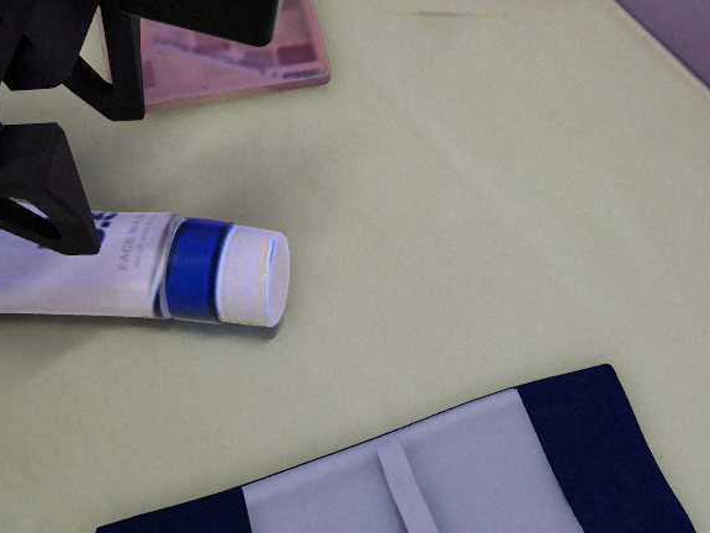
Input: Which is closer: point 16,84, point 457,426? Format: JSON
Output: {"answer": "point 16,84"}
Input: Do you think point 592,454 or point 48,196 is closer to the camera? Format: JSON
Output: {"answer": "point 48,196"}
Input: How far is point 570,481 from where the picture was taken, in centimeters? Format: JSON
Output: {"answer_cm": 42.7}
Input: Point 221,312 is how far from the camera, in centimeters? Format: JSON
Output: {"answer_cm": 43.2}
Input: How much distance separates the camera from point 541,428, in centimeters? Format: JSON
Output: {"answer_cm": 43.7}
